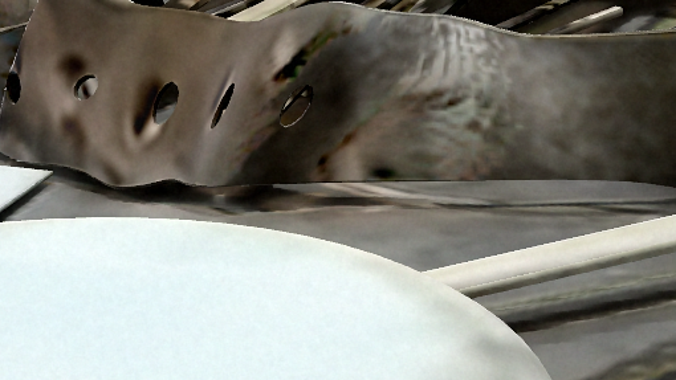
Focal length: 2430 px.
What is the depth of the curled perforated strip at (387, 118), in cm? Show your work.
True size ≈ 3.8 cm
Opposite edges: (387, 10), (387, 181)
Apparent size = 181 - 10 = 171 px
Distance = focal length * true size / apparent size = 2430 * 3.8 / 171 = 54.0 cm
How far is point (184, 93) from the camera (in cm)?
57.2
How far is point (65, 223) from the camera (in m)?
0.382
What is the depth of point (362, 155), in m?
0.551
